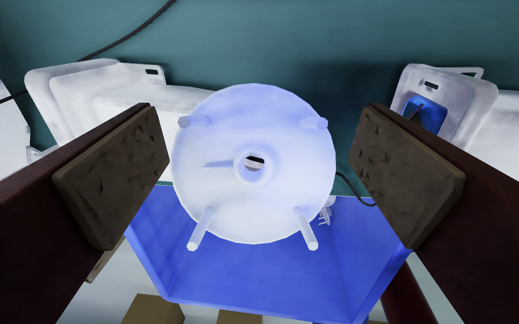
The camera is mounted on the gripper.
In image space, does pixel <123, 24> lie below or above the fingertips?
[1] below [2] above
2

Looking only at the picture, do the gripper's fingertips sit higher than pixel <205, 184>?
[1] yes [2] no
1

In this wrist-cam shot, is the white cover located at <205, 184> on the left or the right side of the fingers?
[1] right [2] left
2

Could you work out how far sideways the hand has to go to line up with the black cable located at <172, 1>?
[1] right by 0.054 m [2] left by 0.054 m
2

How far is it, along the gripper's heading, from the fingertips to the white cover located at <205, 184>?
0.021 m

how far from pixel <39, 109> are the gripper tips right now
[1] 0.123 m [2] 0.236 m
1

